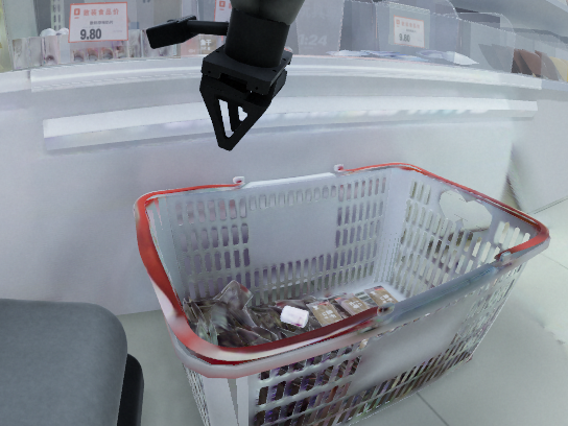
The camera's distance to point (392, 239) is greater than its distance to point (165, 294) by 416 mm.
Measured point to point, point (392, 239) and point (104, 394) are 574 mm apart.
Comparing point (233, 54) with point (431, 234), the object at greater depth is point (431, 234).
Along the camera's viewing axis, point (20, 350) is 254 mm out.
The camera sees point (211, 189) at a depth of 543 mm.
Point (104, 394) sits 259 mm from the camera.
